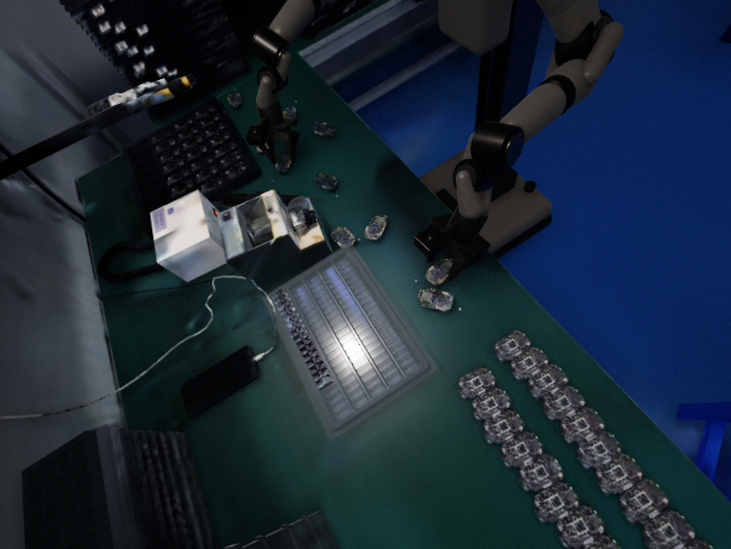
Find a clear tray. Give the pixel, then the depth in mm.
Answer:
[337,289], 717 mm

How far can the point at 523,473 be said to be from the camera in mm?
549

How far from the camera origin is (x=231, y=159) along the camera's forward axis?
97.8 cm

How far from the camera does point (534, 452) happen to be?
0.561 metres

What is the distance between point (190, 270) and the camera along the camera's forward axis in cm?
82.3

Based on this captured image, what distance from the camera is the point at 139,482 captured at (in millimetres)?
530

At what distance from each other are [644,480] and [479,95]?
40.65 inches

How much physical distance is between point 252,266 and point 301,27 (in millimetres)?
550

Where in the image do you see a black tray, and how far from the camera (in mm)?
(150,190), 1004 mm

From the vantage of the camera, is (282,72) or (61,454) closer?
(61,454)

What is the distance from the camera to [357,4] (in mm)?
1202

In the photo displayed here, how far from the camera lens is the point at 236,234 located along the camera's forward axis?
0.703 m

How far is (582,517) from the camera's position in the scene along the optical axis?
51.5cm

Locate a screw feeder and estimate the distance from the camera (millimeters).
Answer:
(278, 244), 693 millimeters

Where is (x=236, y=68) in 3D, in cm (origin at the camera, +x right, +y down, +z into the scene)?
(-42.7, -68.2, 117.9)

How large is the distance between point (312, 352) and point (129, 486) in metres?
0.325

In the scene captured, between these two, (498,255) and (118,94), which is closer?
(118,94)

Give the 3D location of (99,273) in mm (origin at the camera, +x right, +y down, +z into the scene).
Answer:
(-677, -4, 908)

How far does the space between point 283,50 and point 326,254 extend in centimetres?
44.5

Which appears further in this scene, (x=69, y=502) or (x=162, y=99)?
(x=162, y=99)
